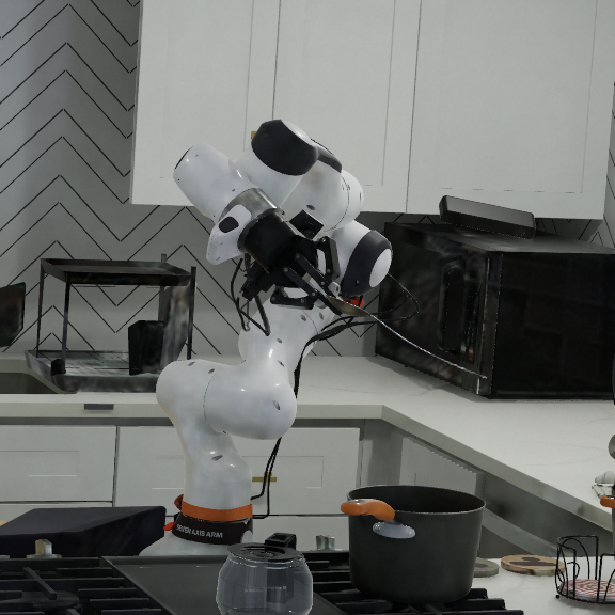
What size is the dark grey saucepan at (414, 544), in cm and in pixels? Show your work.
Physical span ≈ 17.5 cm
Edge pixels: (349, 539), (477, 549)
Span in the image = √((477 − 349)² + (549 − 539)²) = 128 px
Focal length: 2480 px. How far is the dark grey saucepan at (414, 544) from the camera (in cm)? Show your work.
Depth = focal length × physical span ÷ span in the image = 2480 × 17.5 ÷ 128 = 339.1 cm
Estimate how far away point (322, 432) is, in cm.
516.7
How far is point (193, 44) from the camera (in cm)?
528.0
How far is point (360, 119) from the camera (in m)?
5.42
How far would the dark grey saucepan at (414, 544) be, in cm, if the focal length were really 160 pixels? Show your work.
Depth = focal length × physical span ÷ span in the image = 160 × 17.5 ÷ 128 = 21.9 cm
